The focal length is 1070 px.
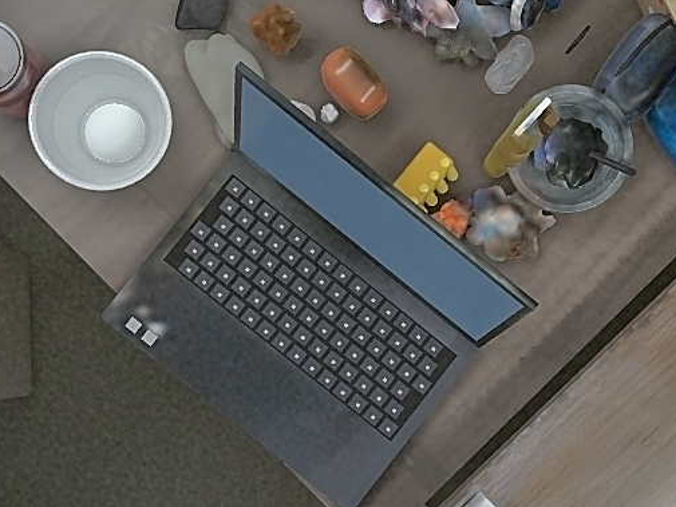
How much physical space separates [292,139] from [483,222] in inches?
9.90

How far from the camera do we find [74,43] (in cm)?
116.9

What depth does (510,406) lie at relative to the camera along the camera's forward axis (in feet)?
3.689

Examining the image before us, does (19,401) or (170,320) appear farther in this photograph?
(19,401)

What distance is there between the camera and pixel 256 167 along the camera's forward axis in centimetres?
113.3

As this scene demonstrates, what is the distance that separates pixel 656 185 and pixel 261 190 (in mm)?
423

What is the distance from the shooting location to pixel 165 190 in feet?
3.784

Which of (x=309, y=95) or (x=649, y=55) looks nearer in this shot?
(x=649, y=55)

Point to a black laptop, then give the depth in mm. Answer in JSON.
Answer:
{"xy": [312, 242], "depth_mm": 1126}

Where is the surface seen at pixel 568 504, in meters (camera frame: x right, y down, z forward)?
(0.227, 0.248, 1.028)

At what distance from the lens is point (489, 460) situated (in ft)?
3.421

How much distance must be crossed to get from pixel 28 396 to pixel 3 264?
257 millimetres

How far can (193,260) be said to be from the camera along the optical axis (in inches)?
44.43

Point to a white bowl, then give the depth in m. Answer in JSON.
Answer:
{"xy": [89, 119], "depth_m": 1.155}

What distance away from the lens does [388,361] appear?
111.4 cm

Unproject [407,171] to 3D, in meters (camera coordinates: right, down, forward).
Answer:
(0.072, -0.083, 1.101)

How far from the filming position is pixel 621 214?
1139 mm

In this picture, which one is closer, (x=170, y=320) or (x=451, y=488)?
(x=170, y=320)

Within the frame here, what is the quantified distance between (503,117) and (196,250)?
35.5cm
